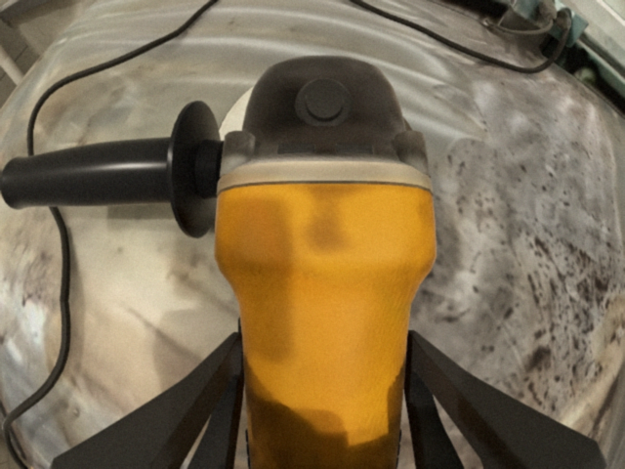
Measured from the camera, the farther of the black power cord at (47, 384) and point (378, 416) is the black power cord at (47, 384).
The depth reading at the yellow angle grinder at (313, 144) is 8.0 cm.
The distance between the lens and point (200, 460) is 6.6 cm.
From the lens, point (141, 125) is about 20.2 cm away.
